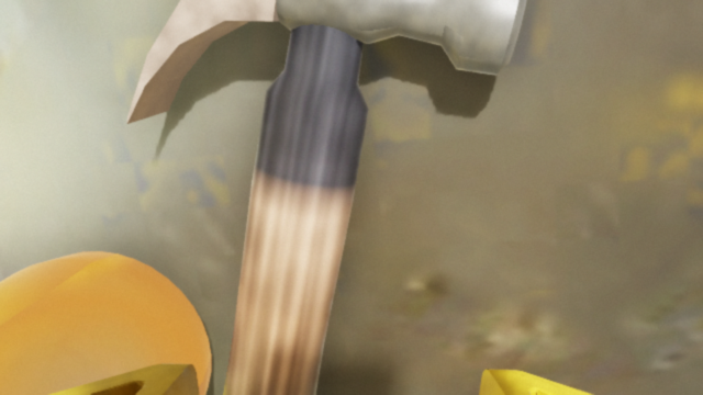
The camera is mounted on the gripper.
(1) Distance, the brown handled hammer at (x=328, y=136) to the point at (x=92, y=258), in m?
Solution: Roughly 0.086 m.
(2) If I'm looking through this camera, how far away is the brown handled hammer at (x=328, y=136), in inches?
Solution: Roughly 6.1 in.
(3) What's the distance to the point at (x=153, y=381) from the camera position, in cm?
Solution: I'd estimate 8.2 cm.
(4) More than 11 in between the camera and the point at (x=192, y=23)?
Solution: no
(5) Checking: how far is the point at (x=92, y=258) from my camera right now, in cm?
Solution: Around 18.6 cm.
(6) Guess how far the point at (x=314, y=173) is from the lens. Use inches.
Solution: Somewhere near 6.2 in.
